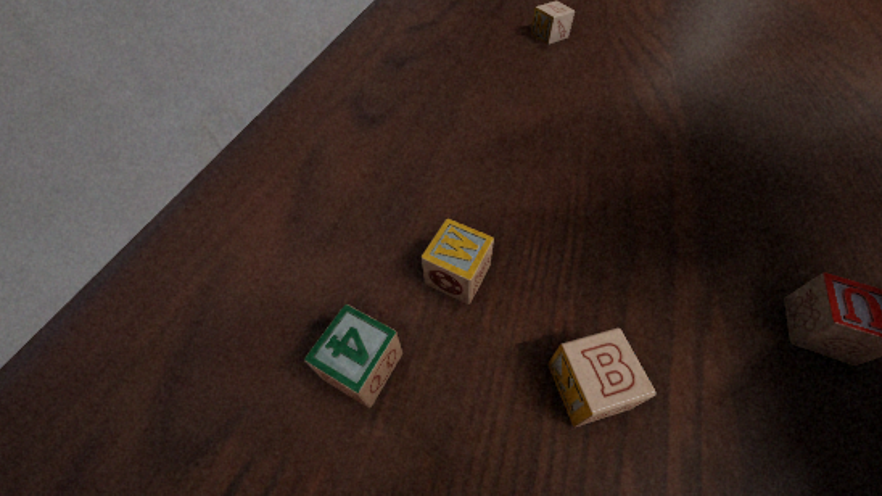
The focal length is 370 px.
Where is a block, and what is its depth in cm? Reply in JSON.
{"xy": [593, 393], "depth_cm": 15.1}
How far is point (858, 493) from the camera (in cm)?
15.5
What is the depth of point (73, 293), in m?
0.208
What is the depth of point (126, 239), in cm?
23.0
